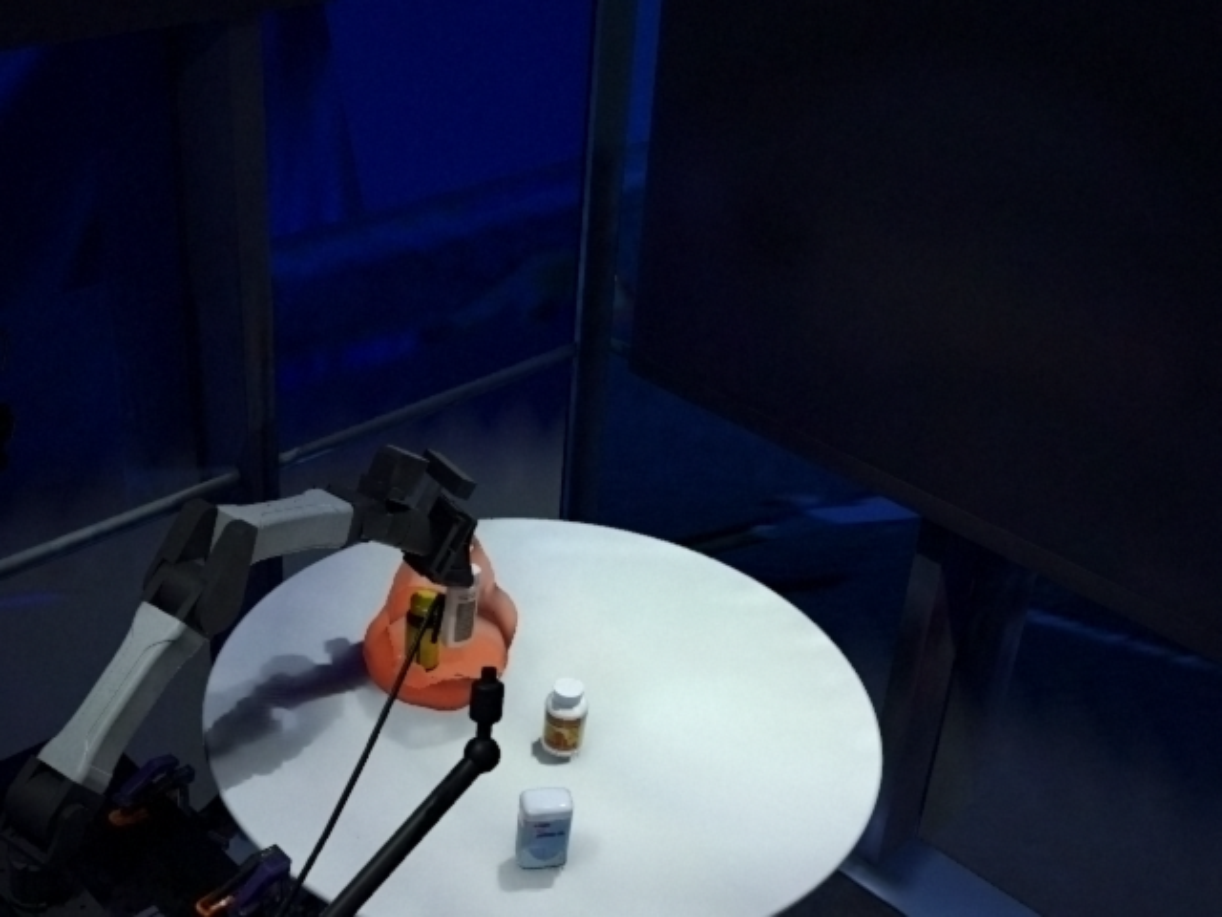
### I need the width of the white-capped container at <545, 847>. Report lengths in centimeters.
6

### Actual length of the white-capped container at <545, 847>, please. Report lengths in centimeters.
10

